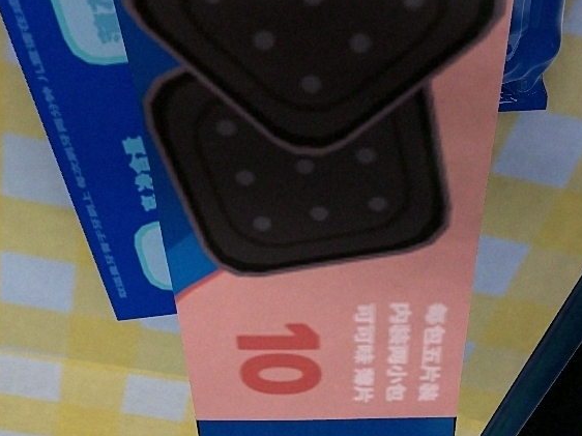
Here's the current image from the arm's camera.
[request] Does pixel (338, 311) fall at a range of less than 7 cm from the camera? Yes or no?
[reply] no
[request] Hey, which is nearer the camera, pixel (471, 31) or pixel (496, 178)? Reply in plain English.
[reply] Closer: pixel (471, 31)
[request] What is the distance between the camera and pixel (223, 50)? A rough figure will do. Reply in plain English.
[reply] Its depth is about 10 cm.
[request] What's the depth of pixel (381, 85) in this frame? A rough figure will do. Reply in plain English.
[reply] That's 10 cm.
